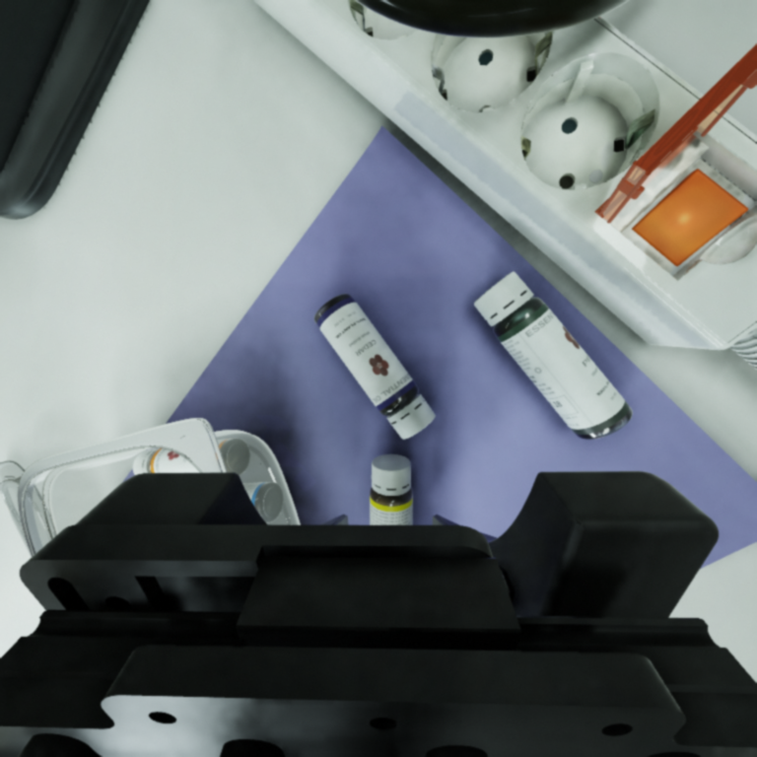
How far is it from the fingertips to the white bottle seen at (385, 390)? Tell me briefly.
Answer: My estimate: 6.7 cm.
How far is it from the fingertips to the surface at (168, 385)? Tell me briefly.
Answer: My estimate: 18.1 cm.
How far is it from the fingertips to the surface at (86, 101)? Tell me briefly.
Answer: My estimate: 31.1 cm.
How far is it from the fingertips to the surface at (356, 13)? Tell me briefly.
Answer: My estimate: 21.9 cm.
